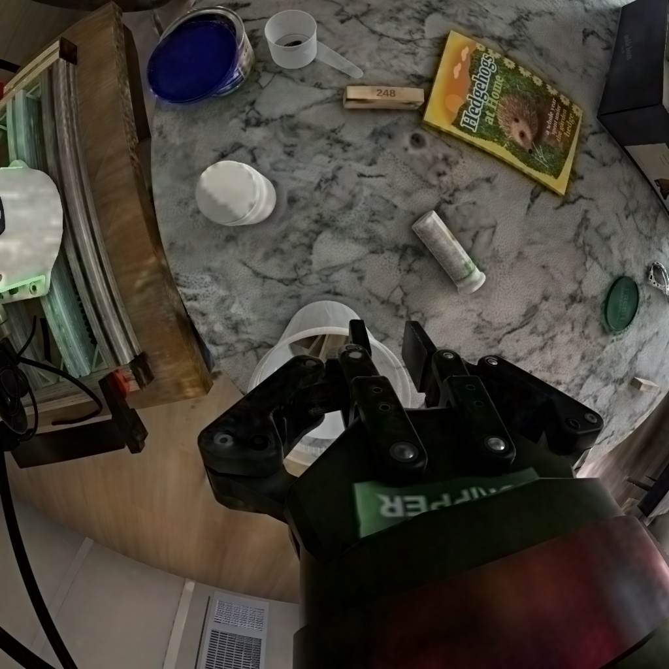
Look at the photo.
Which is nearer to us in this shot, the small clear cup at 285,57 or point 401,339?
the small clear cup at 285,57
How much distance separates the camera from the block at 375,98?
24.9 cm
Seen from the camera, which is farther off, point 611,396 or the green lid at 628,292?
point 611,396
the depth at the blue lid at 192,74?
20.0 cm
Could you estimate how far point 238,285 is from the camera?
33.0 cm
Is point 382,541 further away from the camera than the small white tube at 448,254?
no
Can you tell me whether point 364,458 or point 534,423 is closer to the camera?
point 364,458
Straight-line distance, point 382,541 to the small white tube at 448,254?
29.8 cm
